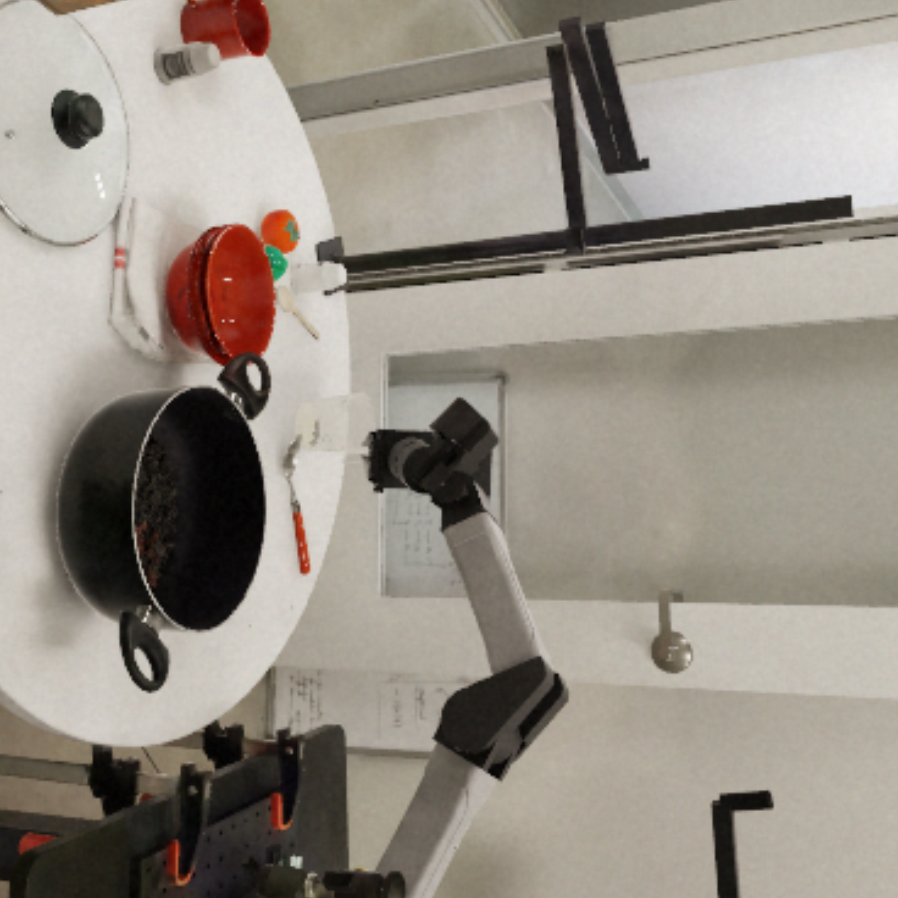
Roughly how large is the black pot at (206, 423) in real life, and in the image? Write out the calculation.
Physical span ≈ 28.2 cm
Edges: (154, 692), (165, 388)
Span in pixels = √((165 − 154)² + (692 − 388)²) = 304 px
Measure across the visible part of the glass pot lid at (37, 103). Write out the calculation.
Physical span ≈ 24.4 cm
Edges: (4, 2), (84, 243)
Span in pixels = √((84 − 4)² + (243 − 2)²) = 254 px
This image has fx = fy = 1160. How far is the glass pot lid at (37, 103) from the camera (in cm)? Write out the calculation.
Depth = focal length × physical span / span in pixels = 1160 × 24.4 / 254 = 111.4 cm
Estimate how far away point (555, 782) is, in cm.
257.9
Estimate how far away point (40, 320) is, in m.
1.122
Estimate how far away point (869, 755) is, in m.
2.330
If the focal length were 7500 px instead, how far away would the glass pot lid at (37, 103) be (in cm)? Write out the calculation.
Depth = focal length × physical span / span in pixels = 7500 × 24.4 / 254 = 720.5 cm
